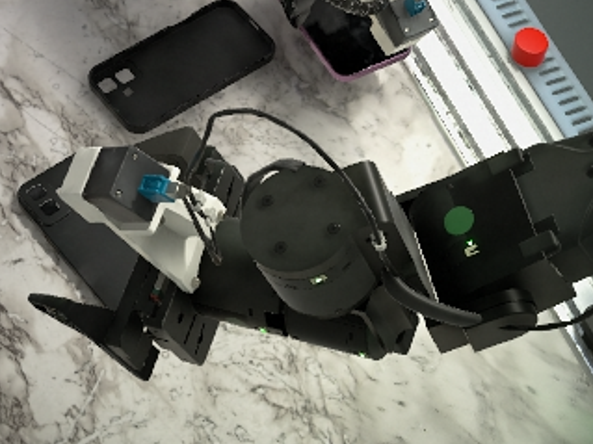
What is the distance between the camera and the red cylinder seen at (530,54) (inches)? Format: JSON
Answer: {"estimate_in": 48.5}
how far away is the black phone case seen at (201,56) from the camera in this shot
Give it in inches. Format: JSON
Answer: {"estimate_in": 48.4}
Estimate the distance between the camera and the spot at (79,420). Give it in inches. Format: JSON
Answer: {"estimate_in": 41.4}
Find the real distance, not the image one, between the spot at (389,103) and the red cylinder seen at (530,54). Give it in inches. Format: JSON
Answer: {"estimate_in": 4.9}
